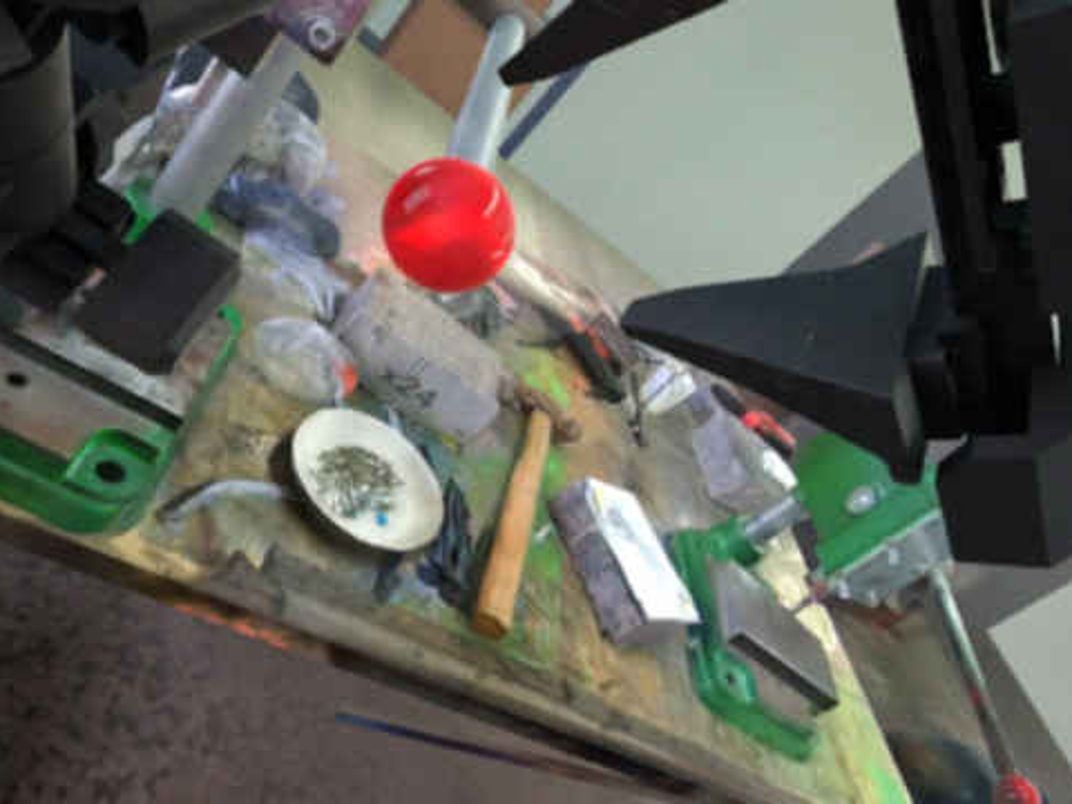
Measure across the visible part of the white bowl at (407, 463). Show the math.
True size ~ 12.1 cm
Edge pixels: (303, 418), (427, 542)
Size in the image = sqrt((427 - 303)**2 + (542 - 418)**2) = 175 px
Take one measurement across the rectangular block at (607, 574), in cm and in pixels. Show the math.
True size ~ 15.5 cm
Edge pixels: (553, 498), (655, 640)
Size in the image = sqrt((655 - 553)**2 + (640 - 498)**2) = 175 px
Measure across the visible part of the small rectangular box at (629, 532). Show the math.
True size ~ 14.4 cm
Edge pixels: (604, 482), (673, 620)
Size in the image = sqrt((673 - 604)**2 + (620 - 482)**2) = 154 px
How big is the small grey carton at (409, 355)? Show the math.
True size ~ 15.4 cm
Edge pixels: (344, 307), (493, 419)
Size in the image = sqrt((493 - 344)**2 + (419 - 307)**2) = 186 px
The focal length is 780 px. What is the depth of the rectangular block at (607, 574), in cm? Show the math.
Depth = focal length * true size / size in the image = 780 * 15.5 / 175 = 69.1 cm
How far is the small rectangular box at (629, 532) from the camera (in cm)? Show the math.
Depth = focal length * true size / size in the image = 780 * 14.4 / 154 = 72.9 cm
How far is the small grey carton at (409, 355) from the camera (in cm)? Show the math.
Depth = focal length * true size / size in the image = 780 * 15.4 / 186 = 64.6 cm
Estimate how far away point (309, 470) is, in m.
0.539
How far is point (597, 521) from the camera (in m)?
0.697
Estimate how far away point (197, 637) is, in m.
1.001
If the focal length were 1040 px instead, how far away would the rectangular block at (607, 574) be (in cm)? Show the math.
Depth = focal length * true size / size in the image = 1040 * 15.5 / 175 = 92.1 cm
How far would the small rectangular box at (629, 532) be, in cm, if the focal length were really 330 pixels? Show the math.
Depth = focal length * true size / size in the image = 330 * 14.4 / 154 = 30.9 cm
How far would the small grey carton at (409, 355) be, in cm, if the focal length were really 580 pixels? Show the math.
Depth = focal length * true size / size in the image = 580 * 15.4 / 186 = 48.0 cm
